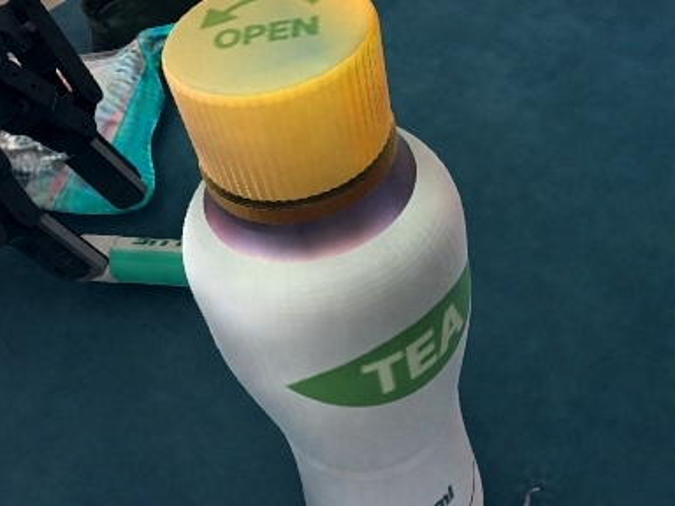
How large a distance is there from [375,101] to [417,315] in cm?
4.4

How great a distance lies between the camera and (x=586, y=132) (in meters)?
0.40

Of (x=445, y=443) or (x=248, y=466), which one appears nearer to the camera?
(x=445, y=443)

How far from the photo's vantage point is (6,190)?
30.4cm

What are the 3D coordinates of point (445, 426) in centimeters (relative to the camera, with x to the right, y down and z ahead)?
(3.0, 4.8, 20.3)

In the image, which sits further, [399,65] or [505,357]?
[399,65]

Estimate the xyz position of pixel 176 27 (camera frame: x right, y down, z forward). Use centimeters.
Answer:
(-2.8, -4.0, 12.9)

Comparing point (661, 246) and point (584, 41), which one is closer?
point (661, 246)

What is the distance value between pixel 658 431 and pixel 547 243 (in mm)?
105

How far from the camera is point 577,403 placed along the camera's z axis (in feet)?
0.99

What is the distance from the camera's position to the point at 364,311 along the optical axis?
0.14 metres

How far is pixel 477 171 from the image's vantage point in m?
0.40

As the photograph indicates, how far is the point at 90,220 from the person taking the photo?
1.386 feet

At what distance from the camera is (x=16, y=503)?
312 millimetres

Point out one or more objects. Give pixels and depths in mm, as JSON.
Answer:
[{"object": "white bottle", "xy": [362, 378], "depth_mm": 152}]

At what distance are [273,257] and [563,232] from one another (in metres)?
0.25

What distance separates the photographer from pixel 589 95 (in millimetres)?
423

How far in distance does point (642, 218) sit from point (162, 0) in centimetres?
37.6
